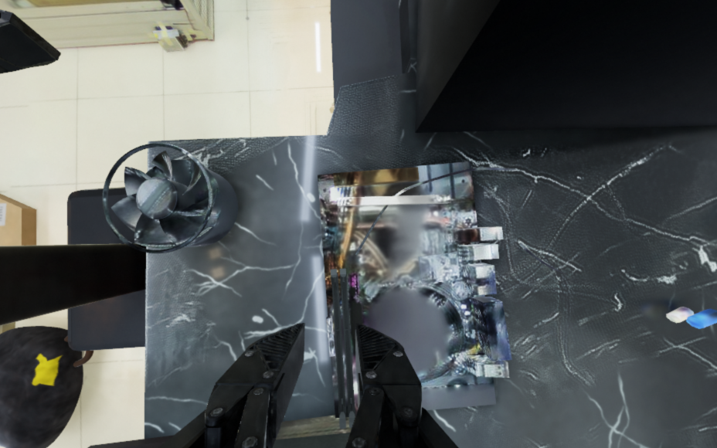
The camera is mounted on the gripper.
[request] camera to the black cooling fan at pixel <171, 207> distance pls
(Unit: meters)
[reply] 0.199 m.
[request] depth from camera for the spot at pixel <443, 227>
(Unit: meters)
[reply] 0.267 m.
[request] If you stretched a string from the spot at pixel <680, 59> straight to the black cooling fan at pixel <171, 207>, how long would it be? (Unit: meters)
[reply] 0.416 m.
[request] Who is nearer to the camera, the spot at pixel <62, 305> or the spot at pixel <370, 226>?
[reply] The spot at pixel <370, 226>.
